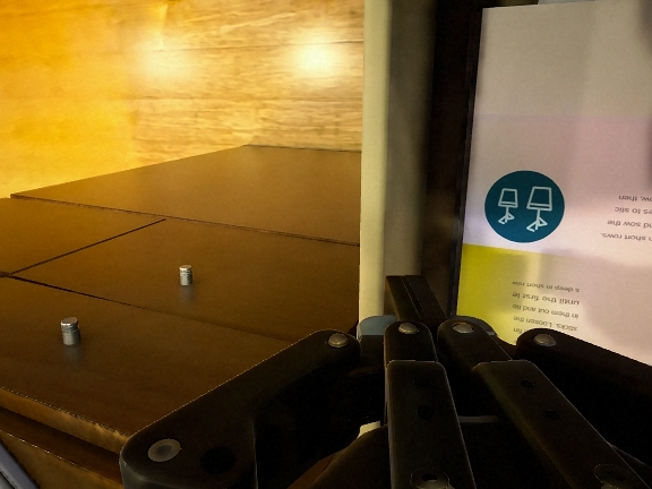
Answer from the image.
Operator: Find the distance between the surface at x=73, y=117 and the camera. (Unit: centimeters) A rough figure will do. Leave out the unit.
Robot: 172
Operator: From where this photo was taken, how far away is the surface at x=223, y=113? (Unit: centimeters) A rough figure will do. Leave out the unit.
Robot: 145
Operator: distance from camera to the surface at x=651, y=123? (Unit: centimeters) A rough figure will do. Leave out the unit.
Robot: 20
